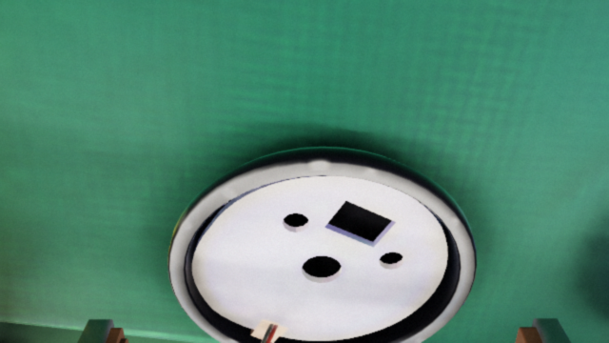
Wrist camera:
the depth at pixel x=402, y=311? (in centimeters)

roughly 15.0 centimeters

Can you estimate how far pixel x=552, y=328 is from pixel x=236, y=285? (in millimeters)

roughly 67 millimeters

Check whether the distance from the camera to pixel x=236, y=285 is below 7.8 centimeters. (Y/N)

N

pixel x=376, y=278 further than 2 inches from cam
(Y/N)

Y

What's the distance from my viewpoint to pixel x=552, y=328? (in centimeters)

roughly 11.7 centimeters

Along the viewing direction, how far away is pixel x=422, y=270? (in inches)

roughly 5.5 inches

